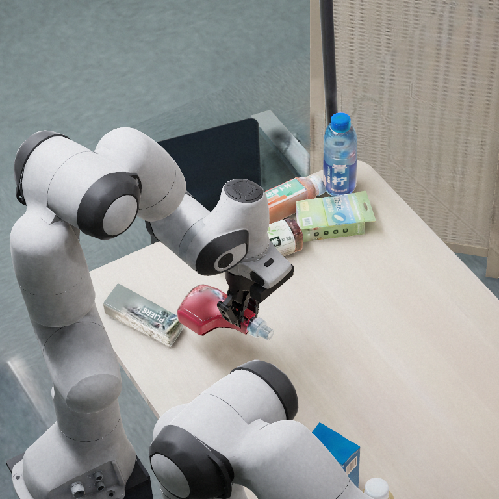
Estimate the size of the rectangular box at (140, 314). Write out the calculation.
Real span: about 16.7 cm
Opposite edges: (108, 296), (179, 335)
Span in the image = sqrt((179 - 108)^2 + (335 - 296)^2) = 81 px
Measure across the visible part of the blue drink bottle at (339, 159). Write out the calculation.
Real span: about 6.8 cm
Opposite edges: (323, 159), (356, 160)
Span in the image = sqrt((356 - 323)^2 + (160 - 159)^2) = 33 px
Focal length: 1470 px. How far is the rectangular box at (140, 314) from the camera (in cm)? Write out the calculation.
Distance from the camera = focal length * real span / span in the image = 1470 * 16.7 / 81 = 303.1 cm
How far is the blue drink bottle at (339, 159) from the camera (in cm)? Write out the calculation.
Distance from the camera = focal length * real span / span in the image = 1470 * 6.8 / 33 = 302.9 cm
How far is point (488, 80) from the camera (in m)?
3.471
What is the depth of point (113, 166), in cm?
218.9
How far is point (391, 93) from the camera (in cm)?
357.1
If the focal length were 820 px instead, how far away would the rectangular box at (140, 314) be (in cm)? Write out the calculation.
Distance from the camera = focal length * real span / span in the image = 820 * 16.7 / 81 = 169.1 cm
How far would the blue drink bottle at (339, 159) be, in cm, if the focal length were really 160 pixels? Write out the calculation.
Distance from the camera = focal length * real span / span in the image = 160 * 6.8 / 33 = 33.0 cm
